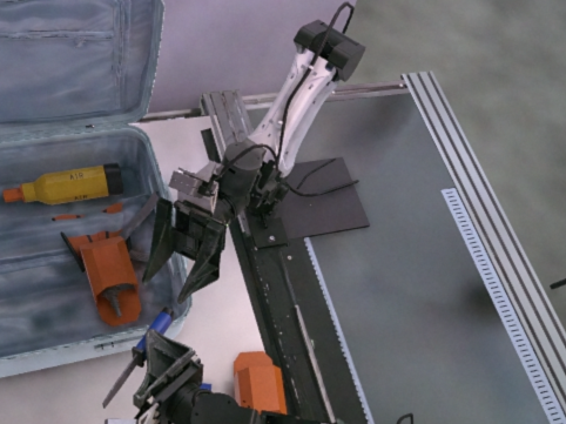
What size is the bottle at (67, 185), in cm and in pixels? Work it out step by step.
True size ≈ 18.2 cm
Edge pixels: (23, 192), (121, 178)
Size in pixels = √((121 - 23)² + (192 - 178)²) = 99 px
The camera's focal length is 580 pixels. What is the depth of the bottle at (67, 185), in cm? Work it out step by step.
Depth = focal length × true size / size in pixels = 580 × 18.2 / 99 = 106.6 cm
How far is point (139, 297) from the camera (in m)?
1.075
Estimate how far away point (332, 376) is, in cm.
108.7
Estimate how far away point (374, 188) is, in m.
1.299
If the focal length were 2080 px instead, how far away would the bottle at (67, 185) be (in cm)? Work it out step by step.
Depth = focal length × true size / size in pixels = 2080 × 18.2 / 99 = 382.4 cm
